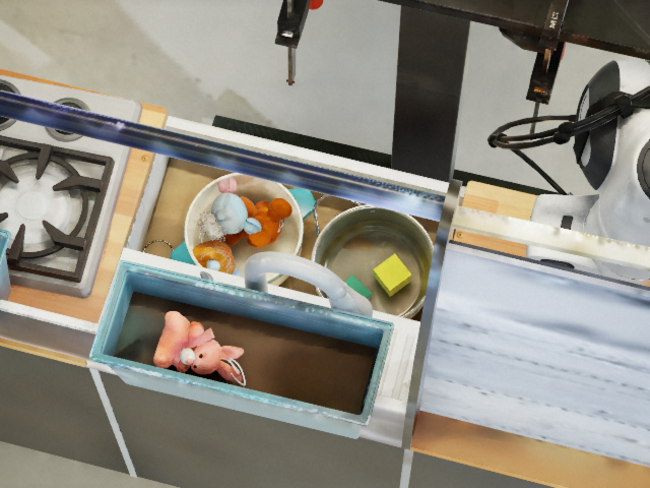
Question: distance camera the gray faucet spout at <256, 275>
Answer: 5.6 feet.

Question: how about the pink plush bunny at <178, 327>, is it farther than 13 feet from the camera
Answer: No.

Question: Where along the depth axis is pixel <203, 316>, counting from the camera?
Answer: 5.8 feet.

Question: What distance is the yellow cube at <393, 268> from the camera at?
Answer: 6.5 feet.

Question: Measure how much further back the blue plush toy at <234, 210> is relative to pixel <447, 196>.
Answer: 1.9 feet.

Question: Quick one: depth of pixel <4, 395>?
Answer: 7.1 feet.

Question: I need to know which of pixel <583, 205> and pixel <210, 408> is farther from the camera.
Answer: Pixel <210, 408>.

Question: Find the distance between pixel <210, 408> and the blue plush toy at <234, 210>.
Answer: 0.7 feet.

